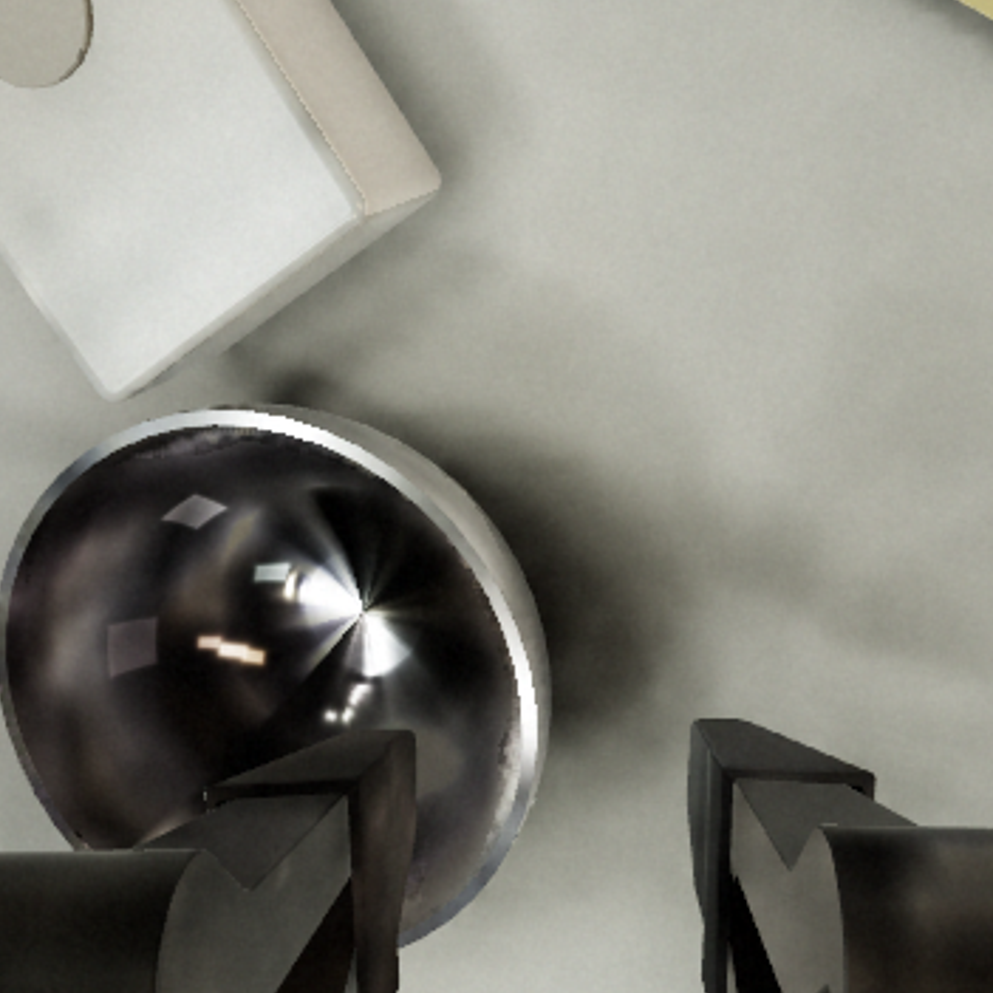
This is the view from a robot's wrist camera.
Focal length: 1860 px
Operator: How far should you strafe to line up with the white rectangular block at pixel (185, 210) (metres)? Tell me briefly.
Robot: 0.037 m to the left, approximately.
Operator: What distance along the pointing axis separates the jaws from the white rectangular block (metres)? Tell me briefly.
Robot: 0.014 m or so.
Operator: Work out how far left or right the spot at pixel (7, 241) is from the claw. Report lengths in metres. Answer in a sentence.
Robot: That's 0.057 m to the left.
Operator: Up or down from the gripper's aim in the wrist cam: how far to the white rectangular block (metres)? Tell me briefly.
Robot: 0.056 m up in the wrist view.
Operator: How far must you still advance to be level with the spot at pixel (7, 241) (metres)? Tell me briefly.
Robot: Around 0.019 m forward.
